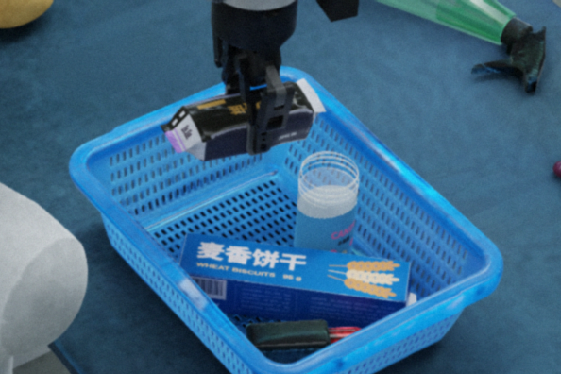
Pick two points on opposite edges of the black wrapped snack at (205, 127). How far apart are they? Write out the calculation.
Real span ≈ 5.7 cm
Edges: (200, 100), (212, 160)
Span in the image = √((212 - 200)² + (160 - 100)²) = 61 px
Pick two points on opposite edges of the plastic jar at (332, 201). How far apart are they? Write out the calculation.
Real span ≈ 5.4 cm
Edges: (297, 198), (356, 204)
Span in the image = √((356 - 297)² + (204 - 198)²) = 59 px
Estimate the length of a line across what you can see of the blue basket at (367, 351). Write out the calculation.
Real span ≈ 25.4 cm
Edges: (180, 319), (375, 135)
Span in the image = √((375 - 180)² + (319 - 135)²) = 268 px
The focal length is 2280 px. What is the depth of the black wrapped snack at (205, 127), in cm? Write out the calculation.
Distance = focal length · real span / span in the image = 2280 · 5.7 / 61 = 213.0 cm
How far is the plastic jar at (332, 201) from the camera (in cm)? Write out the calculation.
Distance = focal length · real span / span in the image = 2280 · 5.4 / 59 = 208.7 cm
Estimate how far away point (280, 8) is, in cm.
193.9
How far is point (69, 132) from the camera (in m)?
2.256
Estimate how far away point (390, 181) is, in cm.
208.6
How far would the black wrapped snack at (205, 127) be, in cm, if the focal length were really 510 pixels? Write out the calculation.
Distance = focal length · real span / span in the image = 510 · 5.7 / 61 = 47.7 cm
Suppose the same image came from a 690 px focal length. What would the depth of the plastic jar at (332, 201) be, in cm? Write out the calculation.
Distance = focal length · real span / span in the image = 690 · 5.4 / 59 = 63.2 cm
